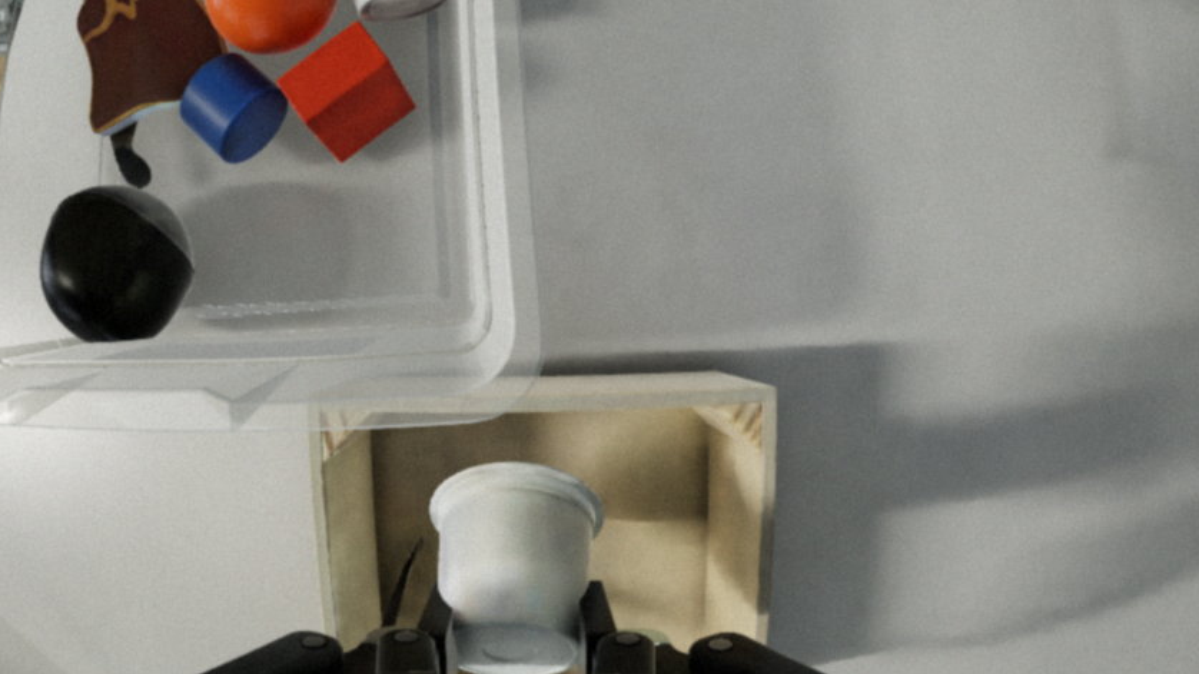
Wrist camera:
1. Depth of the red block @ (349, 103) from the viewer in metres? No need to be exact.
0.22
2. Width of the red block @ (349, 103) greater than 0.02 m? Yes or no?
Yes
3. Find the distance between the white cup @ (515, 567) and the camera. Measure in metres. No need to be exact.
0.15
